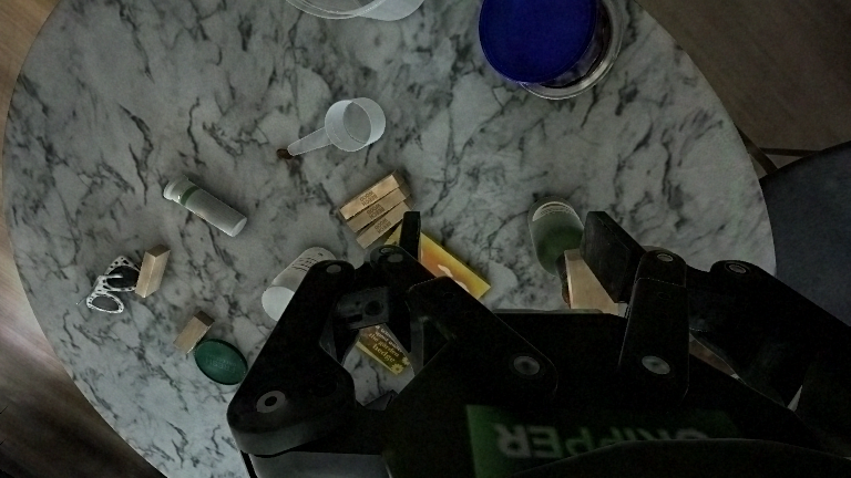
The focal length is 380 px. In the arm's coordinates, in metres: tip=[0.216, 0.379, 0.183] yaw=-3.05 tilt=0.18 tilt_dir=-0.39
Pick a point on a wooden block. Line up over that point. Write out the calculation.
Wooden block: pixel (349, 206)
Going straight down, the gripper lands at: (495, 143)
Error right in the picture ≈ -0.154 m
Error up in the picture ≈ -0.067 m
Picture right, in the arm's axes = (cos(yaw), sin(yaw)) = (cos(-3.05), sin(-3.05)) = (-0.996, -0.091)
Picture up, in the arm's axes = (-sin(yaw), cos(yaw)) = (0.091, -0.996)
Move = error right × picture right + error up × picture up = -0.154 × (-0.996, -0.091) + (-0.067) × (0.091, -0.996) = (0.147, 0.081) m
Target = tip + move = (0.216, 0.379) + (0.147, 0.081) = (0.363, 0.460) m
Distance to move = √(0.147² + 0.081²) = 0.168 m
Already lined up (within 0.02 m)? 0.168 ≥ 0.02, so no
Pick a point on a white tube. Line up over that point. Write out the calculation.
White tube: pixel (198, 207)
Going straight down, the gripper lands at: (495, 143)
Error right in the picture ≈ -0.337 m
Error up in the picture ≈ -0.076 m
Picture right, in the arm's axes = (cos(yaw), sin(yaw)) = (cos(-3.05), sin(-3.05)) = (-0.996, -0.091)
Picture up, in the arm's axes = (-sin(yaw), cos(yaw)) = (0.091, -0.996)
Move = error right × picture right + error up × picture up = -0.337 × (-0.996, -0.091) + (-0.076) × (0.091, -0.996) = (0.329, 0.106) m
Target = tip + move = (0.216, 0.379) + (0.329, 0.106) = (0.545, 0.485) m
Distance to move = √(0.329² + 0.106²) = 0.346 m
Already lined up (within 0.02 m)? 0.346 ≥ 0.02, so no
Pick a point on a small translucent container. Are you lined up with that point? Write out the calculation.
Small translucent container: pixel (344, 122)
Going straight down, the gripper lands at: (495, 143)
Error right in the picture ≈ -0.161 m
Error up in the picture ≈ 0.019 m
Picture right, in the arm's axes = (cos(yaw), sin(yaw)) = (cos(-3.05), sin(-3.05)) = (-0.996, -0.091)
Picture up, in the arm's axes = (-sin(yaw), cos(yaw)) = (0.091, -0.996)
Move = error right × picture right + error up × picture up = -0.161 × (-0.996, -0.091) + 0.019 × (0.091, -0.996) = (0.162, -0.004) m
Target = tip + move = (0.216, 0.379) + (0.162, -0.004) = (0.378, 0.375) m
Distance to move = √(0.162² + (-0.004)²) = 0.162 m
Lined up (within 0.02 m)? 0.162 ≥ 0.02, so no
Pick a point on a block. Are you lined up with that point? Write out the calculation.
Block: pixel (372, 229)
Going straight down, the gripper lands at: (495, 143)
Error right in the picture ≈ -0.129 m
Error up in the picture ≈ -0.094 m
Picture right, in the arm's axes = (cos(yaw), sin(yaw)) = (cos(-3.05), sin(-3.05)) = (-0.996, -0.091)
Picture up, in the arm's axes = (-sin(yaw), cos(yaw)) = (0.091, -0.996)
Move = error right × picture right + error up × picture up = -0.129 × (-0.996, -0.091) + (-0.094) × (0.091, -0.996) = (0.120, 0.105) m
Target = tip + move = (0.216, 0.379) + (0.120, 0.105) = (0.336, 0.484) m
Distance to move = √(0.120² + 0.105²) = 0.159 m
Lined up (within 0.02 m)? 0.159 ≥ 0.02, so no
